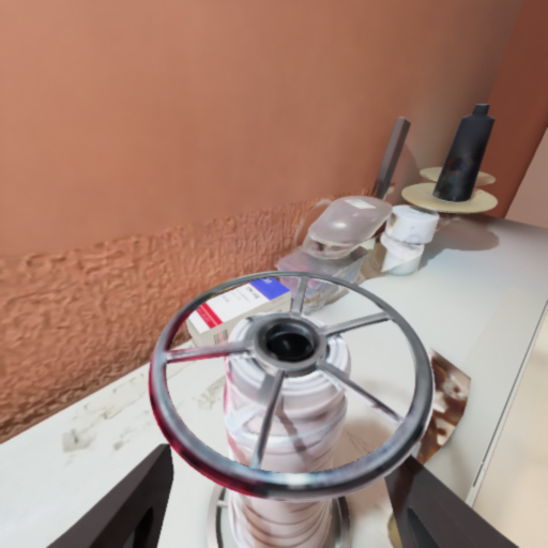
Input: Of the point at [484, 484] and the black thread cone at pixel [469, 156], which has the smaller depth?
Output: The point at [484, 484].
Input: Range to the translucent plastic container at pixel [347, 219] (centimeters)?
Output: 28.7 centimeters.
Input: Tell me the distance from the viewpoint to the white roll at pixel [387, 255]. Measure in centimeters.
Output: 38.0 centimeters.
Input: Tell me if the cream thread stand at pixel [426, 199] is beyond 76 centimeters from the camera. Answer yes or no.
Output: No.
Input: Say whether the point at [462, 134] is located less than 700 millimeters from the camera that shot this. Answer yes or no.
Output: Yes.
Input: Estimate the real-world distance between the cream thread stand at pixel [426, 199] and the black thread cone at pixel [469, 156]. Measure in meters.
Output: 0.068 meters.
